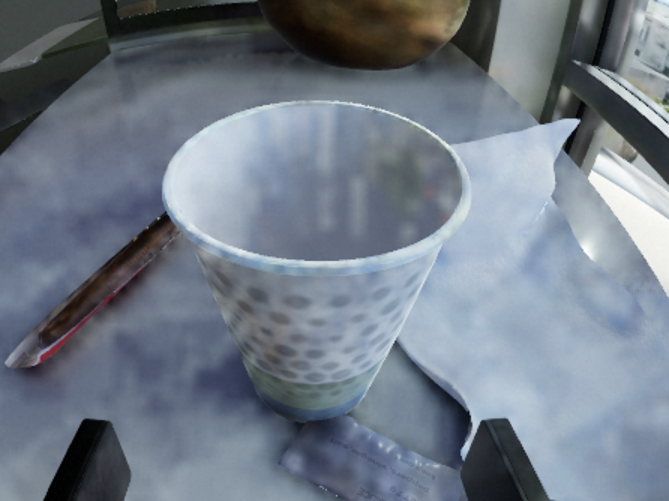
- to reach the paper cup seen at 285,195 the gripper should move how much each direction in its frame
(in cm) Answer in a sentence.
- I'd say 0.3 cm to the left, 3.5 cm up and 8.9 cm forward.
- how much up/down does the arm need to go, in the end effector's frame, to face the small flat packet seen at 353,462 straight on
(in cm) Tell me briefly.
- Target offset 6.1 cm down.
- Lateral offset, tool tip to the small flat packet seen at 353,462? (in cm) Answer in a sentence.
- My estimate is 2.5 cm to the right.
